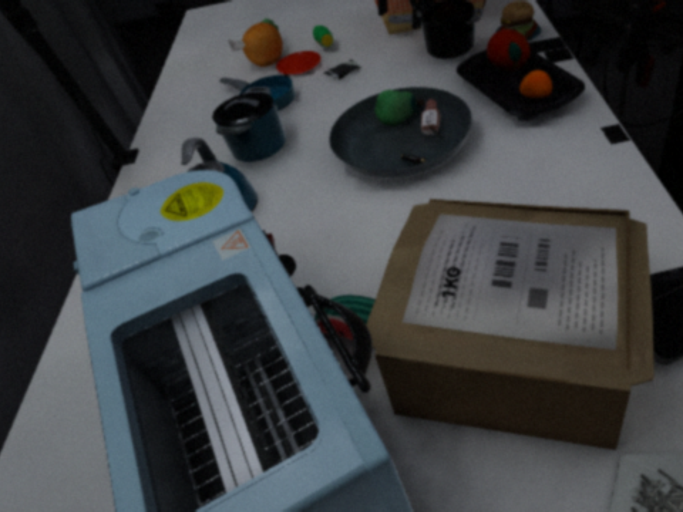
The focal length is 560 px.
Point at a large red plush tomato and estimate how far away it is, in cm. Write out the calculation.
Pixel: (503, 43)
Edge pixels: (493, 35), (523, 65)
Span in the image = sqrt((523 - 493)^2 + (65 - 35)^2) = 42 px
Actual span: about 7.9 cm
Distance = focal length * actual span / span in the image = 560 * 7.9 / 42 = 105.3 cm
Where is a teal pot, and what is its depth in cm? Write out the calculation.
Pixel: (263, 131)
Edge pixels: (228, 147), (281, 121)
Span in the image = sqrt((281 - 228)^2 + (147 - 121)^2) = 59 px
Actual span: about 10.7 cm
Distance = focal length * actual span / span in the image = 560 * 10.7 / 59 = 101.6 cm
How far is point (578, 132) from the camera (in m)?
0.95
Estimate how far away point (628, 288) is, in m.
0.57
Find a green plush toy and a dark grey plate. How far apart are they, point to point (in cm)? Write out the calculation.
Green plush toy: pixel (401, 108), depth: about 100.9 cm
Dark grey plate: pixel (373, 151), depth: about 99.0 cm
Offset in the image plane: about 9.4 cm
Depth offset = 100.9 - 99.0 = 1.9 cm
Total distance = sqrt(offset in the image plane^2 + depth offset^2) = sqrt(9.4^2 + 1.9^2) = 9.6 cm
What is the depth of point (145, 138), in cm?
115.6
